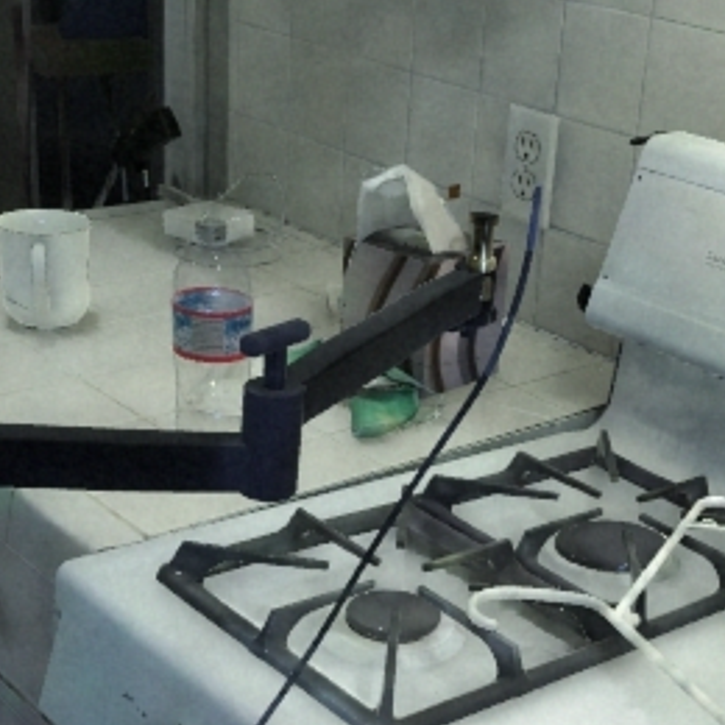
Depth of the spot at pixel <712, 185> minus depth of the spot at pixel <179, 486>? (Unit: meters) Round it.
0.6 m
Range to the spot at pixel <324, 124>? (Unit: meters) Round it.
1.8 m
Tell me if the spot at pixel <210, 614> is farther away than the spot at pixel <324, 79>.
Nope
Say how far the spot at pixel <179, 486> is from the spot at pixel <651, 177>. (Unit: meters) Round it.
0.8 m
